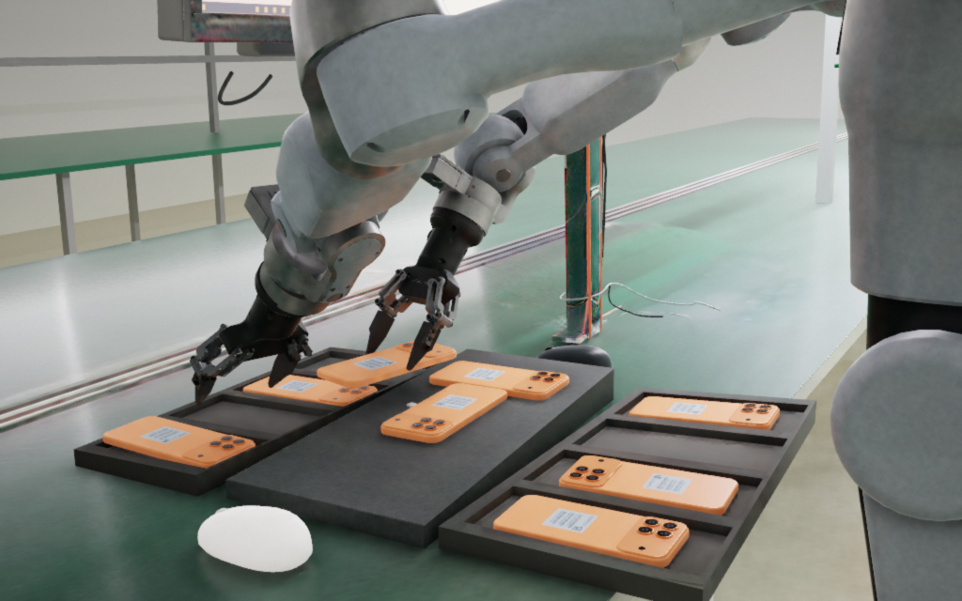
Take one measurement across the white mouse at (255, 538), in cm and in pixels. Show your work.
Physical span ≈ 5.8 cm
Opposite edges: (255, 506), (255, 570)
Span in pixels = 570 − 506 = 64 px
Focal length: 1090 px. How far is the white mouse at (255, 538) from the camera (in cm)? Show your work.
Depth = focal length × physical span / span in pixels = 1090 × 5.8 / 64 = 98.8 cm
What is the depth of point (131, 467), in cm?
113.2
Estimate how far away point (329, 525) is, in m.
1.02
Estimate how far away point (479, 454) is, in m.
1.11
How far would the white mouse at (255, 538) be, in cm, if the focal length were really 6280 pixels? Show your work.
Depth = focal length × physical span / span in pixels = 6280 × 5.8 / 64 = 569.1 cm
